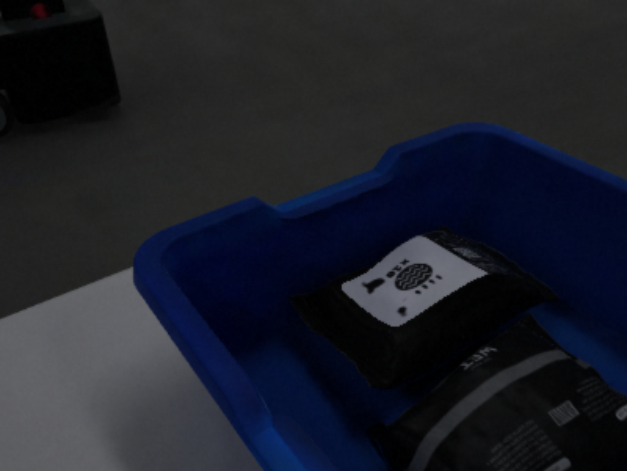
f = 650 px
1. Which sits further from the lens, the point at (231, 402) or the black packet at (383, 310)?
the black packet at (383, 310)
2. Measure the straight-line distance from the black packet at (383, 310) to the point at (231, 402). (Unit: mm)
121 mm
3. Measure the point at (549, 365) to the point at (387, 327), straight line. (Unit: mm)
76 mm
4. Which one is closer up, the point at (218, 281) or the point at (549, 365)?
the point at (549, 365)
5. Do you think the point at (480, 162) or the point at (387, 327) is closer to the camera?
the point at (387, 327)
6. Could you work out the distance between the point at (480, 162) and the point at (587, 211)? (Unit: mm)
74 mm
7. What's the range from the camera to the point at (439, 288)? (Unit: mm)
320 mm
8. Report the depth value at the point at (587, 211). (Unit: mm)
346 mm
